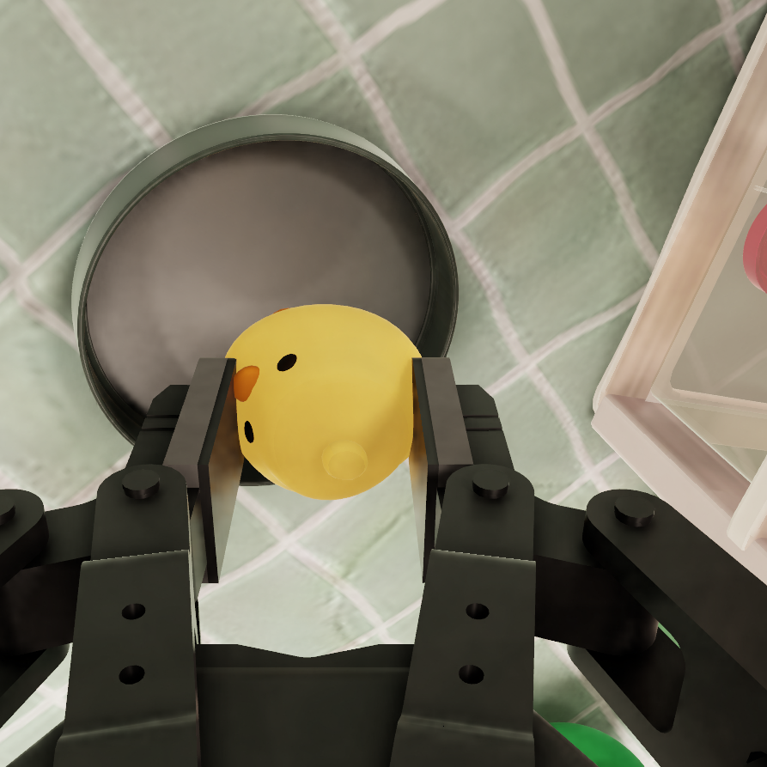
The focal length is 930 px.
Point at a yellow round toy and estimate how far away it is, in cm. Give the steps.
Pixel: (340, 441)
Endpoints: (308, 497), (328, 304)
Apparent span = sqrt((328 - 308)**2 + (497 - 304)**2) = 194 px
Physical span ~ 3.4 cm
Depth = focal length * physical span / apparent span = 930 * 3.4 / 194 = 16.3 cm
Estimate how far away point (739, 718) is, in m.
0.100
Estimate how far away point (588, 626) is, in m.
0.125
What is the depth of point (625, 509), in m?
0.120
